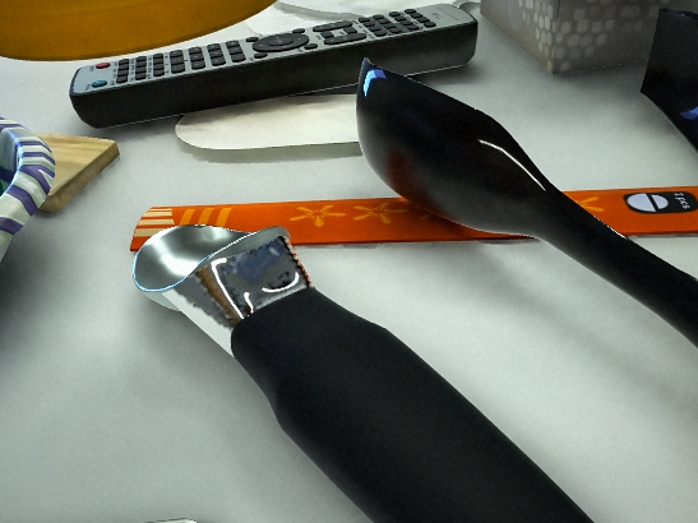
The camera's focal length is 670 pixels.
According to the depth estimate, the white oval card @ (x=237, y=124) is 317mm from the camera.
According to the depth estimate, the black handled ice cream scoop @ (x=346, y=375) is 149mm from the camera.
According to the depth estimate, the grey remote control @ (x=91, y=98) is 313mm from the camera.
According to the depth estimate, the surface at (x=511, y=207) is 201mm from the camera.
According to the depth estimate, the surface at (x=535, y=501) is 126mm from the camera.
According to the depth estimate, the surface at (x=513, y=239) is 229mm from the camera.
